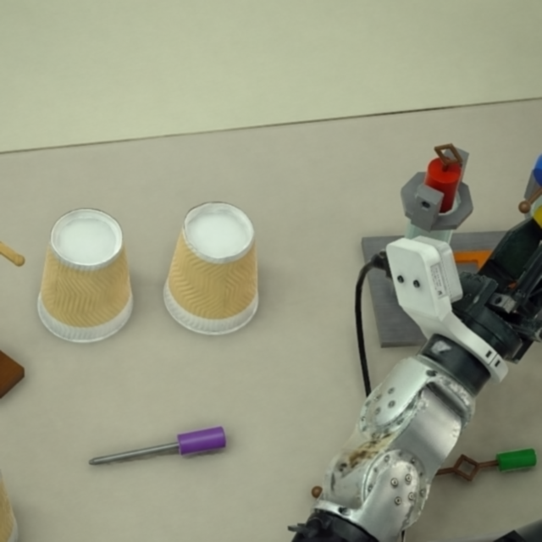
### Range to the red cylinder seen at (x=445, y=174)?
It's about 4.7 ft away.

### Need depth of the surface at (x=451, y=174) from the camera.
Depth: 4.7 ft.

### Estimate the camera's range to the purple-handled metal rod seen at (x=197, y=443).
4.7 ft from the camera.

### From this vantage point, how far off is the thin brown rod seen at (x=506, y=459)?
The thin brown rod seen at (x=506, y=459) sits about 4.8 ft away.

